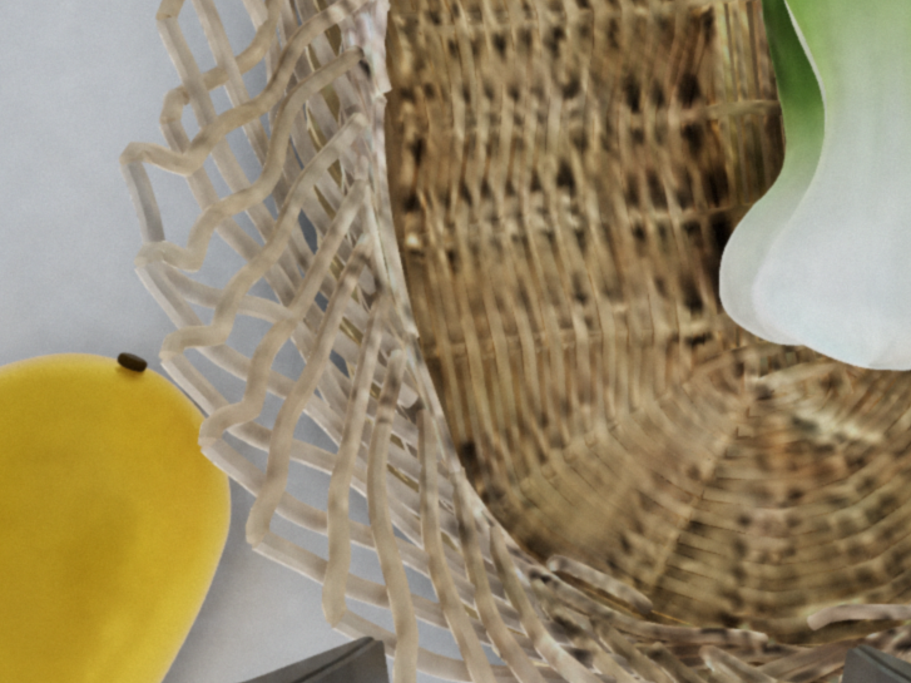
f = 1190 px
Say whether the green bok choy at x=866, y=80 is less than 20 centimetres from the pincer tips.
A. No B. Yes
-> B
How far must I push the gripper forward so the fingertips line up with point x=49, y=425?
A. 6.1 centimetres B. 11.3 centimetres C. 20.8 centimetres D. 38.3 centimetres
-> A
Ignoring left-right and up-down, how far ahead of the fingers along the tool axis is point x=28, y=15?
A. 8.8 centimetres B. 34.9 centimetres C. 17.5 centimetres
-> C
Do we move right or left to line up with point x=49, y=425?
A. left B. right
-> A
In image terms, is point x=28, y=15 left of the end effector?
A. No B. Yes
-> B
